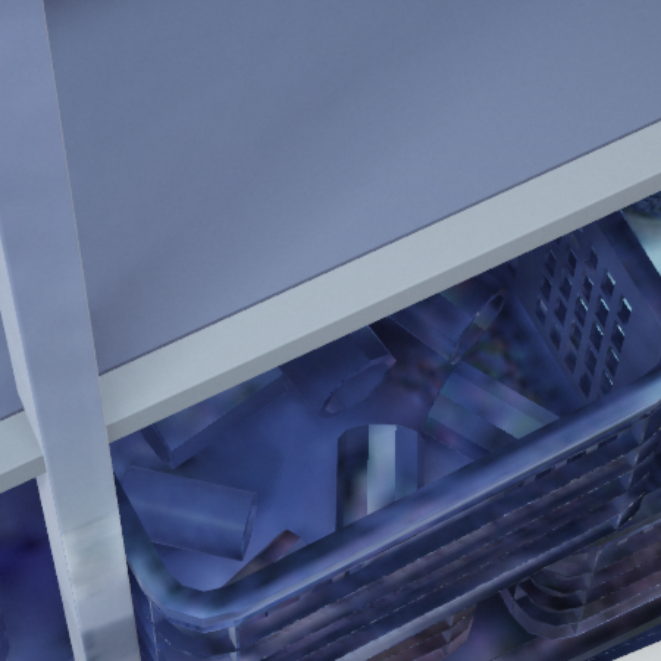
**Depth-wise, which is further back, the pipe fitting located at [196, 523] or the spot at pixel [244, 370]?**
the pipe fitting located at [196, 523]

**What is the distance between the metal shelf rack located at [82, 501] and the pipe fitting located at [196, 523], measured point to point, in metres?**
0.33 metres

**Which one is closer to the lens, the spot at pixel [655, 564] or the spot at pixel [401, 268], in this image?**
the spot at pixel [401, 268]

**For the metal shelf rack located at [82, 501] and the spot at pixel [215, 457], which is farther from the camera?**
the spot at pixel [215, 457]

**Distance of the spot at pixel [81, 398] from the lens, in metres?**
1.40 metres

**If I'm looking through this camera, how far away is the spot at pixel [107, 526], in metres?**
1.56 metres

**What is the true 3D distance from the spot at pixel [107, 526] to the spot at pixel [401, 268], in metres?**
0.20 metres

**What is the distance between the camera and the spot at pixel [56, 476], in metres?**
1.47 metres

